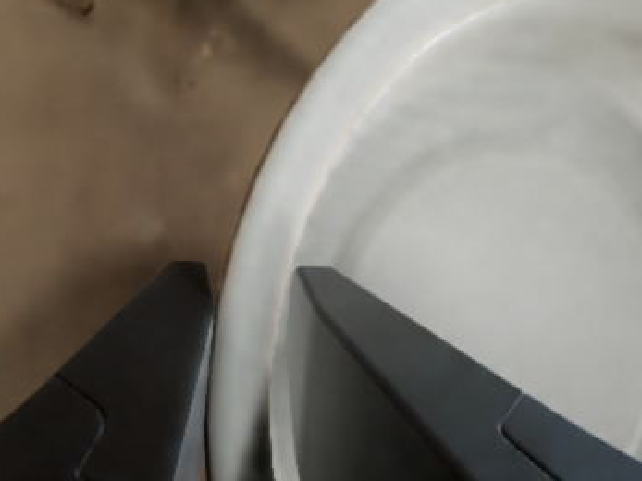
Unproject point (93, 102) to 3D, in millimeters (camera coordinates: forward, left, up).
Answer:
(206, 48, 29)

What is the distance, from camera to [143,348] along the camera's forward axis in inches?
3.08

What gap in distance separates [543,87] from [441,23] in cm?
3.6

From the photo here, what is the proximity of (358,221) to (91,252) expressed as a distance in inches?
4.01

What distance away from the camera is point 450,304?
0.425 ft

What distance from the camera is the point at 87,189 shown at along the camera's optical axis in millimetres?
207

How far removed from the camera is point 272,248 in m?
0.093

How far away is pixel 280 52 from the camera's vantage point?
24.2 cm

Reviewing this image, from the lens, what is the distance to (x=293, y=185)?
9.4 centimetres

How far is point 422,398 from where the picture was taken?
7.4cm

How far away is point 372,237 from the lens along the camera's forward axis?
12.3cm

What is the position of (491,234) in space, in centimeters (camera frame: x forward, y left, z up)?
(13.2, -2.2, 0.1)

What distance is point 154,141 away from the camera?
0.218 m

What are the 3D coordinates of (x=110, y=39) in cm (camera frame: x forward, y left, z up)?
(20.8, 4.5, 4.3)
